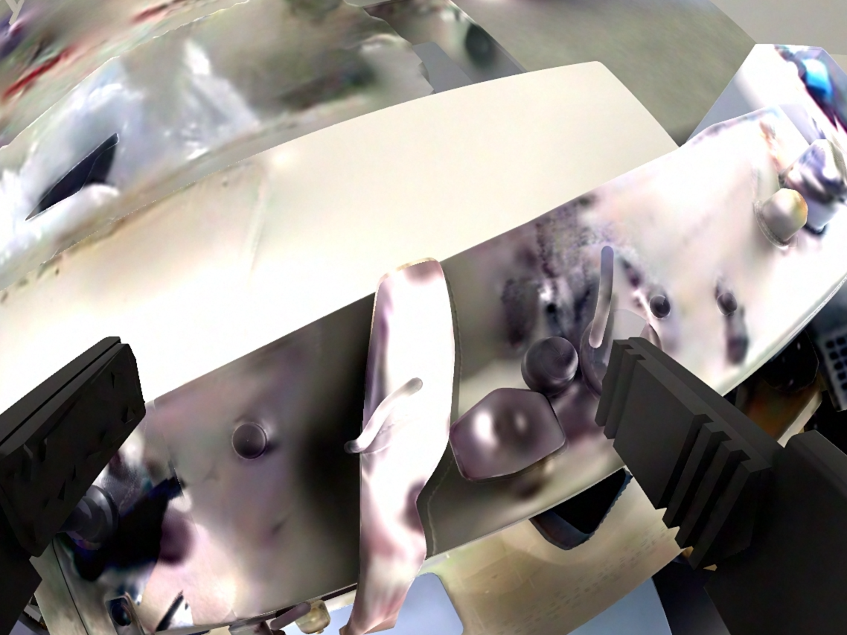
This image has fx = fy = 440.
Prompt: In the left-right direction, how far is the point at (293,541) from the fingers in inches?
Response: Left 1in.

Prompt: if the hand moves 2in straight ahead, does it still fall short of the point at (293,541)
Yes or no?
Response: No.

Prompt: How far do the arm's fingertips sit from the pinkish-white strip in inches?
Response: 2in.

Prompt: Q: lateral offset of the point at (549,486) from the end effector's fingertips. (in inches)
Response: Right 2in.

Prompt: The point at (490,365), left of the hand or right of it?
Response: Right.

Prompt: What distance along the pointing axis separates the jaws from the point at (490,365) in inches?
Response: 2in.

Prompt: How far forward until the jaws are level with the point at (549,486) in inches?
Response: 1in.

